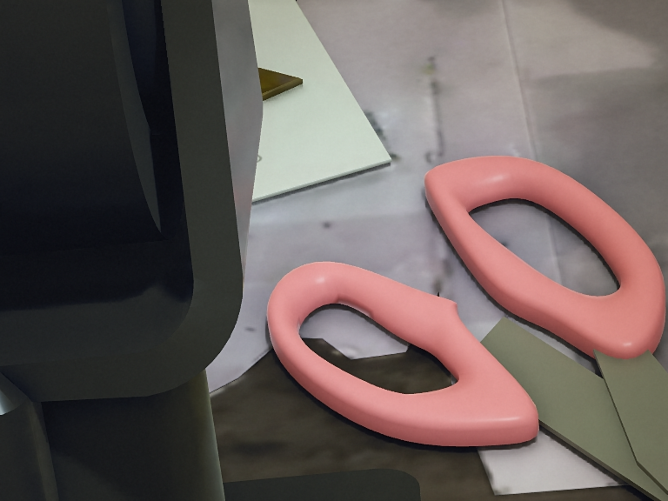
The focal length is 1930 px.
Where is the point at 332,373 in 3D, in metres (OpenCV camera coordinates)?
(0.000, 0.027, 0.421)

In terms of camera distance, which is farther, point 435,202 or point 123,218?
point 435,202

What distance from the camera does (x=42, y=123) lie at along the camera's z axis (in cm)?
17.7

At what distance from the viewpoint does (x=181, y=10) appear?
0.594 feet

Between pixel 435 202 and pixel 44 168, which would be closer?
pixel 44 168

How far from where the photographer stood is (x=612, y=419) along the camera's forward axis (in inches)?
16.07

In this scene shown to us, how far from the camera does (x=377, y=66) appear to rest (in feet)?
1.729

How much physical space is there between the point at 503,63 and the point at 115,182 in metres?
0.348

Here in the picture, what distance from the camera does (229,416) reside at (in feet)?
1.405

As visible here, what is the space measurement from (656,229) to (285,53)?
12.6 centimetres

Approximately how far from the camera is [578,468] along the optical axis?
0.403 m

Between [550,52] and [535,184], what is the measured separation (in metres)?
0.067

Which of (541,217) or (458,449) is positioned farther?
(541,217)

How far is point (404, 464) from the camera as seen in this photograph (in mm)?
410

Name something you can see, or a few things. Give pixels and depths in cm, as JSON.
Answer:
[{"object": "pink scissors", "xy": [543, 384], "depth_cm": 41.9}]

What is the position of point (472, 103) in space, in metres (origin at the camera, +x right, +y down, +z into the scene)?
(0.037, -0.039, 0.509)

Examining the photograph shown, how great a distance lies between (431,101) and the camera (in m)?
0.511

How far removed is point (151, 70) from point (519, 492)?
230 millimetres
